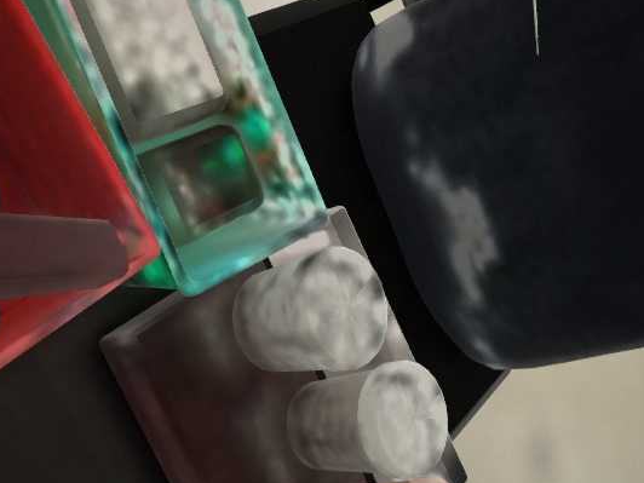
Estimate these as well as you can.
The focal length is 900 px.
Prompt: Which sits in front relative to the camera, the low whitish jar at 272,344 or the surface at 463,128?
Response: The low whitish jar at 272,344 is in front.

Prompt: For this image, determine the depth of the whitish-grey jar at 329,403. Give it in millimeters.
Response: That's 385 millimeters.

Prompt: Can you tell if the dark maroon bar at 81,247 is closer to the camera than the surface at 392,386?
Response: yes

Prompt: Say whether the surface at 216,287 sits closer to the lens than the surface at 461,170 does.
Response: yes

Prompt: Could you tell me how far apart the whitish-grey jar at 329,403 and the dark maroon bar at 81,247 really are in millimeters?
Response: I get 160 millimeters.

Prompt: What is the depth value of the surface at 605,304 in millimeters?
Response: The camera is 787 millimeters from the surface at 605,304.

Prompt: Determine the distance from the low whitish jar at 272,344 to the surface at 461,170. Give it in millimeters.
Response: ~465 millimeters

